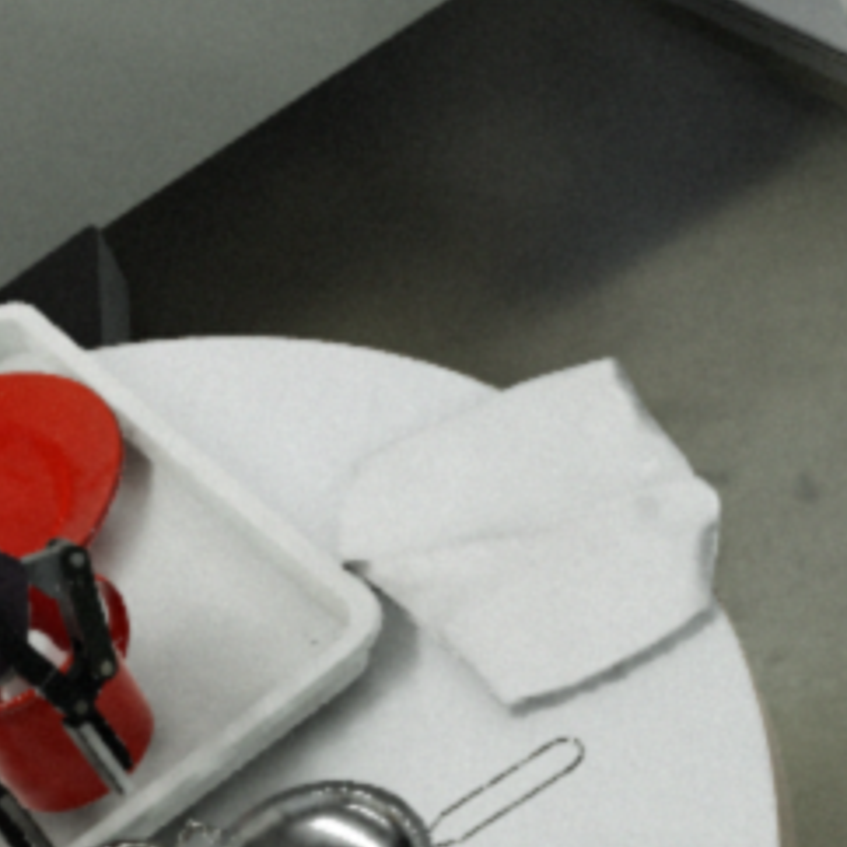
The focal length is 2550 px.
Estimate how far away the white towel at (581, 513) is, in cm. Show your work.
Actual size ~ 15.6 cm
Edges: (395, 607), (686, 462)
Apparent size = sqrt((686 - 395)**2 + (607 - 462)**2) = 325 px
Distance from the camera = focal length * actual size / apparent size = 2550 * 15.6 / 325 = 122.4 cm
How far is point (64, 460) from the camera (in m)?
1.402
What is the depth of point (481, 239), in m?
2.750
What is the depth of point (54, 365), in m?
1.485
